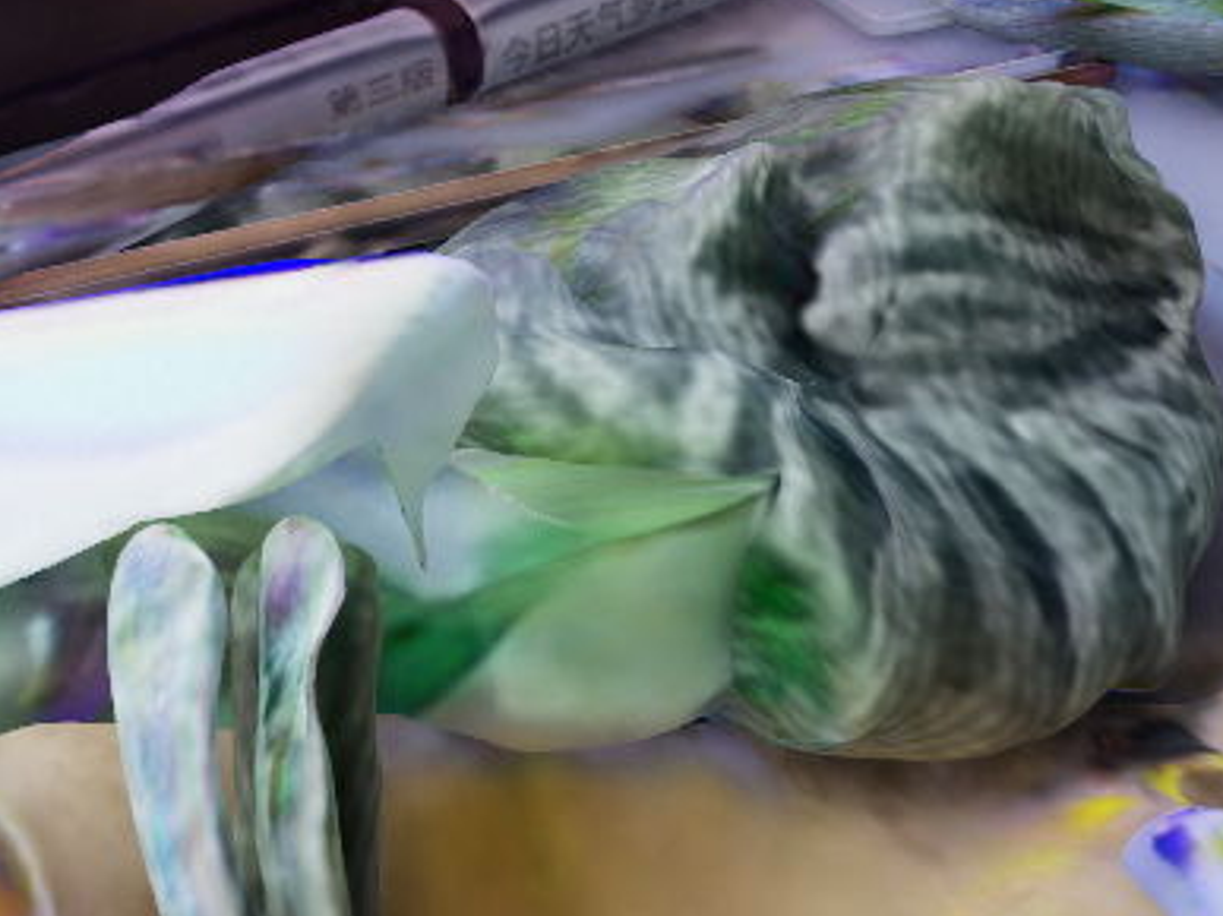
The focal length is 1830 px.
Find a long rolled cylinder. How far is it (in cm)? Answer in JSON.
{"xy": [472, 52], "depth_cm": 49.8}
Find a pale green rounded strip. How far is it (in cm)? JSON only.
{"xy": [292, 810], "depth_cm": 19.9}
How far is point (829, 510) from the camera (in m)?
0.27
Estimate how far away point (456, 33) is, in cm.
49.6
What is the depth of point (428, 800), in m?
0.24
